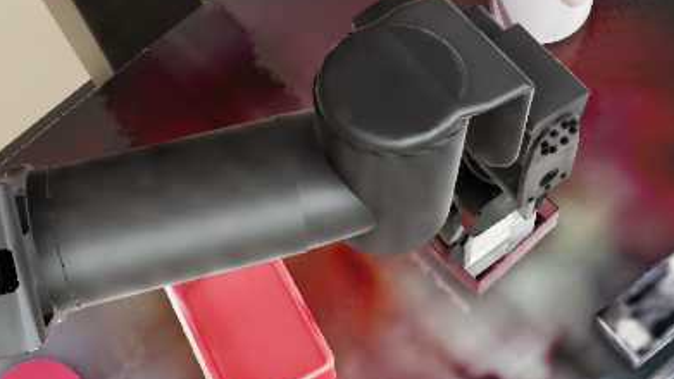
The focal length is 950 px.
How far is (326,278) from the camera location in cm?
82.6

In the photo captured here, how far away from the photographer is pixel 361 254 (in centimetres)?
83.3

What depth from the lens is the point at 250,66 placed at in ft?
3.056

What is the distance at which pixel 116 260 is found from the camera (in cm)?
46.6

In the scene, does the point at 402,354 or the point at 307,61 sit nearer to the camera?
the point at 402,354

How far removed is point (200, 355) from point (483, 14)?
1.191 feet

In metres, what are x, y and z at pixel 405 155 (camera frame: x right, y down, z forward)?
(0.032, -0.016, 0.445)

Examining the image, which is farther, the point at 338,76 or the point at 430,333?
the point at 430,333

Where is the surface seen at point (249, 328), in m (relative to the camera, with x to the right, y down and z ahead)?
(-0.075, 0.118, 0.811)

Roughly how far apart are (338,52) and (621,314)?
1.352 feet

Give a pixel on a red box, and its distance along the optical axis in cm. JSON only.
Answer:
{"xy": [238, 321], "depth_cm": 81.4}

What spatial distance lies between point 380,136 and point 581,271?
0.422 metres

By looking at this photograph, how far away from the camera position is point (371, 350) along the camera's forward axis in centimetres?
79.4

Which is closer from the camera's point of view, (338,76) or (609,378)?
(338,76)

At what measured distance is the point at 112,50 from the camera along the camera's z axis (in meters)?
1.136

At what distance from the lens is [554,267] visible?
80.9 centimetres

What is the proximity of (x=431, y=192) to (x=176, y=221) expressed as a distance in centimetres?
13.0

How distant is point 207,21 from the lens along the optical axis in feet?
3.153
